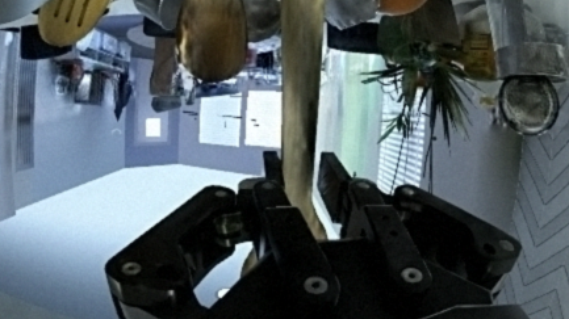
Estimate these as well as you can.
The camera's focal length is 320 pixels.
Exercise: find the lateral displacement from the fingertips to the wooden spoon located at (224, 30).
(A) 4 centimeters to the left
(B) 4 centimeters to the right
A

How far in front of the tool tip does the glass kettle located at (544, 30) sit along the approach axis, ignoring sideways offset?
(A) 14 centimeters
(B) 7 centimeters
A

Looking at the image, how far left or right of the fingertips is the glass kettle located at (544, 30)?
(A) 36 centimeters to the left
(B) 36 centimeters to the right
B

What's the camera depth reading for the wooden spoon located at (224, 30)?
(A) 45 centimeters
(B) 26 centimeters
B

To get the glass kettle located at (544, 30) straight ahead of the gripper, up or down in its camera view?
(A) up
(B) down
A

